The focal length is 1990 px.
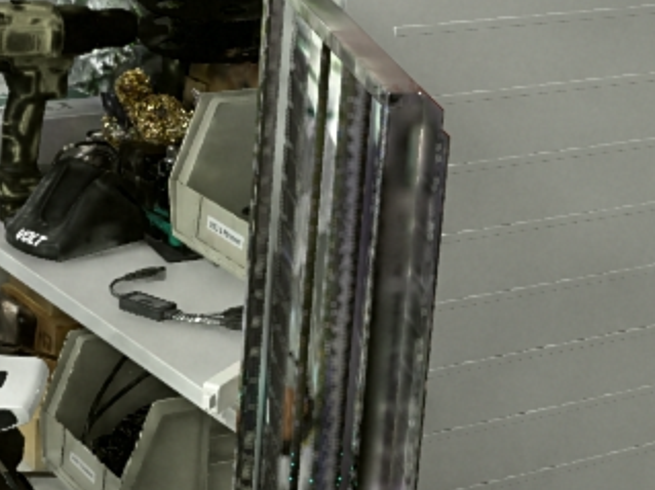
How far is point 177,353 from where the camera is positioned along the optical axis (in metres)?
1.77

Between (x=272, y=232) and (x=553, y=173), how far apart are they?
245 millimetres

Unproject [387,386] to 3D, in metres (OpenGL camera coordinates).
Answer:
(0.034, -0.082, -1.164)

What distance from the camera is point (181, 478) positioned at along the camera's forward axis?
82.05 inches

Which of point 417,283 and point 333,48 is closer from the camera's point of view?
point 417,283

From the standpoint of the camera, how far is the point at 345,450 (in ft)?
4.22

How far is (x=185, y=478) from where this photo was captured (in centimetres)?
208.7

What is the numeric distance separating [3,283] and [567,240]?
3.229 feet

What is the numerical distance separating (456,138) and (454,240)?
0.08 meters

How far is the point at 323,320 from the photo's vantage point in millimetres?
1271

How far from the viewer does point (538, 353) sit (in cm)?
165.9

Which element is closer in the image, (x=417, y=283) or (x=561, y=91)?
(x=417, y=283)

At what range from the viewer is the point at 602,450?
1.74 meters

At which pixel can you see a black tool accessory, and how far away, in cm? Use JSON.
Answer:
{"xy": [46, 228], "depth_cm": 198.7}

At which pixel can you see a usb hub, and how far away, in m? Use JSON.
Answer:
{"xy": [130, 300], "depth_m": 1.851}

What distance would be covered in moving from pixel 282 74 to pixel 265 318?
194 mm

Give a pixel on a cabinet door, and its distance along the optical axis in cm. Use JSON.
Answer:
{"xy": [323, 398], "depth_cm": 128.7}

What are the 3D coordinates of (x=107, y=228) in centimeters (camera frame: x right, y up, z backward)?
(-22.2, 1.6, -201.2)

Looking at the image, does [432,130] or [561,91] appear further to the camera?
[561,91]

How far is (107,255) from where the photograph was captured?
2.00m
